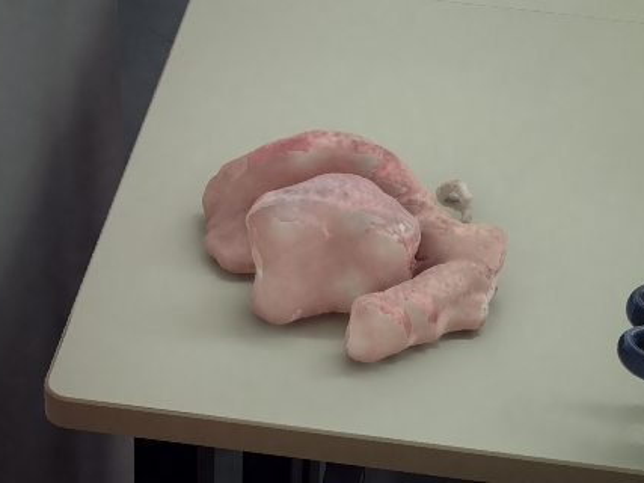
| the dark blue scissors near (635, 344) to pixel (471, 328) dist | 0.12 m |
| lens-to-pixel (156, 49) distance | 3.09 m |
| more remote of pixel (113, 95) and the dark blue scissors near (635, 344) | pixel (113, 95) |
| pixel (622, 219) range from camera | 1.54 m |
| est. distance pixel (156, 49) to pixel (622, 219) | 1.60 m |
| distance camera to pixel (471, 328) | 1.45 m |
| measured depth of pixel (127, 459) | 2.09 m |
